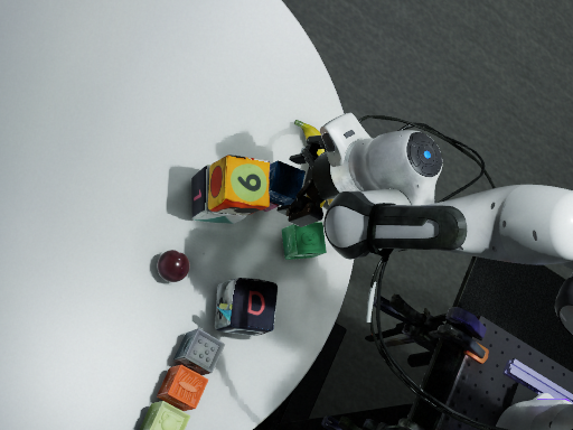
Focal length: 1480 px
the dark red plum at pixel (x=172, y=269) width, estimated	0.05 meters
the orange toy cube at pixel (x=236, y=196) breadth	0.10 meters
